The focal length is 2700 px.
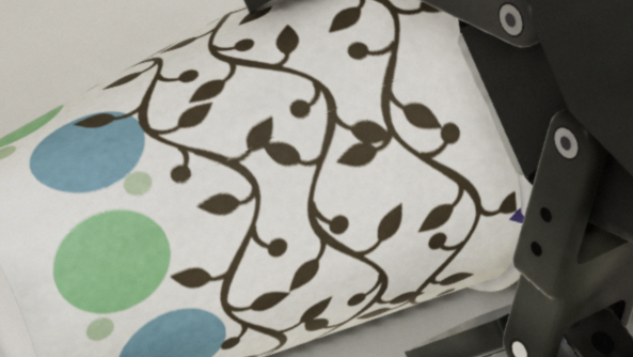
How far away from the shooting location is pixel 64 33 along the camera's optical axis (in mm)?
731

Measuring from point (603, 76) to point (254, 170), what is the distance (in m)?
0.120

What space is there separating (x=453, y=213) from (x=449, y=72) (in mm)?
30

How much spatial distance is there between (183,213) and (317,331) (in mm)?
49

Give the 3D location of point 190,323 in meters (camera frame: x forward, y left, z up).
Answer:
(0.565, 0.026, -0.030)

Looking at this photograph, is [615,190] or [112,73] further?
[112,73]

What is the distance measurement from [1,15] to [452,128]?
20.3cm

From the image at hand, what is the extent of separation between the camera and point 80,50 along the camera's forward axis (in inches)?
28.46

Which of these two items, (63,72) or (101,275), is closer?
(101,275)

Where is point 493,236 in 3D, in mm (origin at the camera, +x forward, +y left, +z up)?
(591, -39, -13)

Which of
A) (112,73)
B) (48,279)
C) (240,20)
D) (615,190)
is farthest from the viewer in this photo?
(112,73)

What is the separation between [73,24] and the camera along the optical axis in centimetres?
73.5

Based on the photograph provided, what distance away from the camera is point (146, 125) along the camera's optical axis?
1.859 feet

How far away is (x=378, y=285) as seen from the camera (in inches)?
23.00

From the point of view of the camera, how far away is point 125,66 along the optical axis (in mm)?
716

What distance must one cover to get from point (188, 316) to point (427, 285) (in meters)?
0.060

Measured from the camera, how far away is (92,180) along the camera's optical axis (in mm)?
559

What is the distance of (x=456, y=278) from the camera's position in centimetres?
59.8

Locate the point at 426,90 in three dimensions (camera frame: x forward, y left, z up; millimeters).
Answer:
(575, -23, 19)

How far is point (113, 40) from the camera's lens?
72.7cm

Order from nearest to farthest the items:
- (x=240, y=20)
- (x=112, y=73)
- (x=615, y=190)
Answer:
(x=615, y=190), (x=240, y=20), (x=112, y=73)

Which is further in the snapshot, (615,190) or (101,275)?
(101,275)

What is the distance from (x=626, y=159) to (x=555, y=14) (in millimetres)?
29
